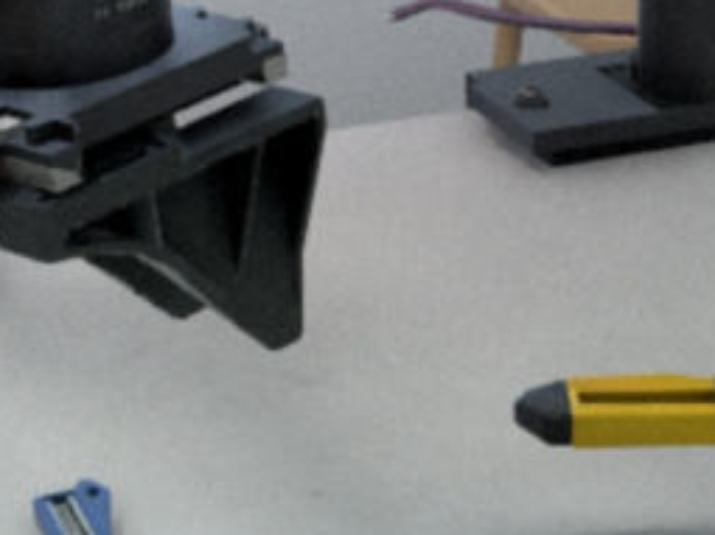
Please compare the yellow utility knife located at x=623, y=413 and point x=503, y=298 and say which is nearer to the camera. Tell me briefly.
That would be the yellow utility knife located at x=623, y=413.

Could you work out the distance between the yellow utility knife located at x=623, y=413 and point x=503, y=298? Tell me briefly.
I'd say 23.8 centimeters.

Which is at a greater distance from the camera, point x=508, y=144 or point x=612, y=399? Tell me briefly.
Point x=508, y=144 sits farther back.

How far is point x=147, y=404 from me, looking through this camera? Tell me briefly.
Depth: 97.2 centimeters.

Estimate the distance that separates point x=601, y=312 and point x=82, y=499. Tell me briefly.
I get 25.3 centimeters.

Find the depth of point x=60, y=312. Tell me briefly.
The camera is 105.5 centimeters from point x=60, y=312.

